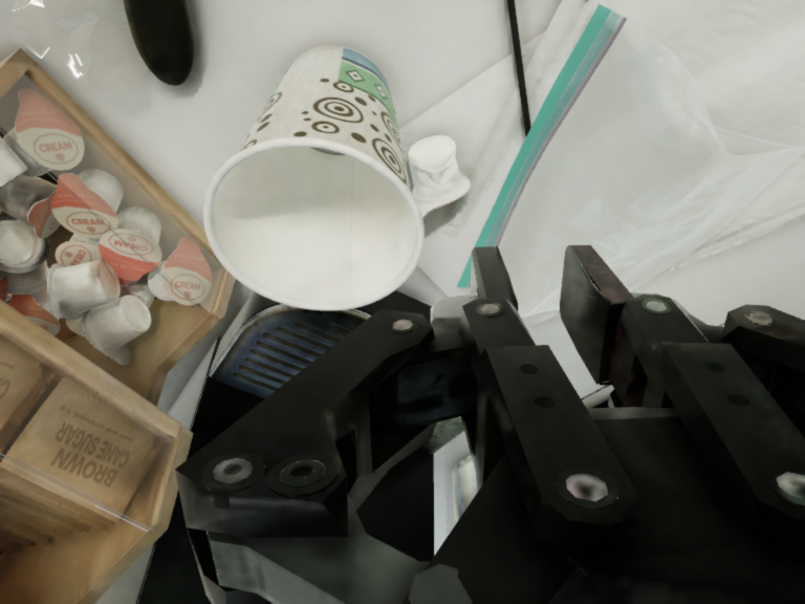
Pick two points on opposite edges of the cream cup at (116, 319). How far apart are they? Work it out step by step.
True size ≈ 3.9 cm
Endpoints: (98, 350), (131, 295)
Size in pixels = √((131 - 98)² + (350 - 295)²) = 64 px
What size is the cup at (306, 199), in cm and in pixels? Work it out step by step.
True size ≈ 10.6 cm
Endpoints: (277, 83), (335, 310)
Size in pixels = √((335 - 277)² + (310 - 83)²) = 234 px
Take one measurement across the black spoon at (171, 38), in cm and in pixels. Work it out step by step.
True size ≈ 2.9 cm
Endpoints: (135, 46), (193, 34)
Size in pixels = √((193 - 135)² + (46 - 34)²) = 59 px
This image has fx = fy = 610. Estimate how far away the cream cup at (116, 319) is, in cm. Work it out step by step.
Distance from the camera = focal length × true size / size in pixels = 610 × 3.9 / 64 = 37.2 cm
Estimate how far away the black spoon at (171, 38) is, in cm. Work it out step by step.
Distance from the camera = focal length × true size / size in pixels = 610 × 2.9 / 59 = 30.0 cm
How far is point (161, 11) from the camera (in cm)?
27.2
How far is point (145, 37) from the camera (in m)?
0.283
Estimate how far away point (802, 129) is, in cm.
33.0
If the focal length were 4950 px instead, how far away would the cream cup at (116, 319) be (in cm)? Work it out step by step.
Distance from the camera = focal length × true size / size in pixels = 4950 × 3.9 / 64 = 301.6 cm
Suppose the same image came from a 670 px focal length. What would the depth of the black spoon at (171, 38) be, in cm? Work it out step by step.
Distance from the camera = focal length × true size / size in pixels = 670 × 2.9 / 59 = 32.9 cm
